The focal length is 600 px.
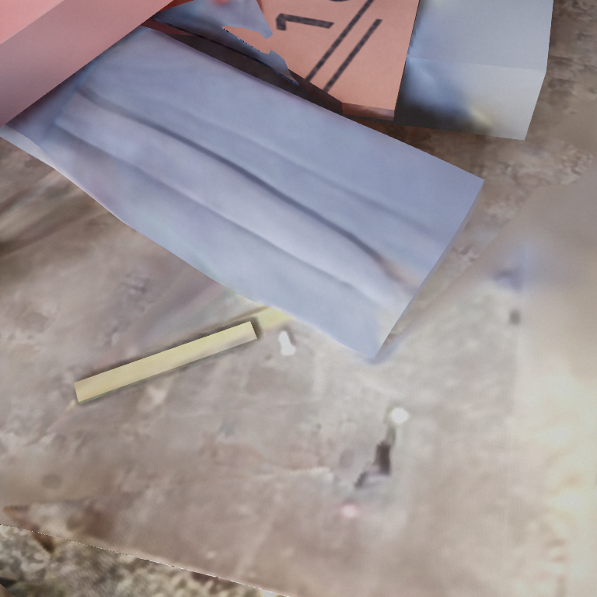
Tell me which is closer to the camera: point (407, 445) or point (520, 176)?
point (407, 445)

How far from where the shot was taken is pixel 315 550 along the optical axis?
0.51 m

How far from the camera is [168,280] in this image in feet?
2.13

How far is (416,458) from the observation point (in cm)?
55.1

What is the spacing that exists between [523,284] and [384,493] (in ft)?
0.91

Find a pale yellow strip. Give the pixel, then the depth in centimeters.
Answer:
(220,345), 60.3 centimeters

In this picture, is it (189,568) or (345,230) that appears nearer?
(189,568)

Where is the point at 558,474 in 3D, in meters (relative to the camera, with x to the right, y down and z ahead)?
(0.237, 0.160, 0.543)

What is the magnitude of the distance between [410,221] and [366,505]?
10.68 inches

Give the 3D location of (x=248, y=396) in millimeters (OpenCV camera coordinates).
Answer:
(-49, 96, 582)

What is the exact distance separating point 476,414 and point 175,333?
31.1cm

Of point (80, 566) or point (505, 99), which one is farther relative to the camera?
point (505, 99)

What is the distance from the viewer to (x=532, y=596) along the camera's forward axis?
1.616ft

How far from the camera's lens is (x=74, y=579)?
0.50 m

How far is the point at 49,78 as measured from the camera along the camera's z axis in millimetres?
627

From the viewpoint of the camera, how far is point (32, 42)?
58.9 cm

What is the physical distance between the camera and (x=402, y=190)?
23.49 inches

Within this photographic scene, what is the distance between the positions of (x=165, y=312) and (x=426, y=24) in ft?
1.49
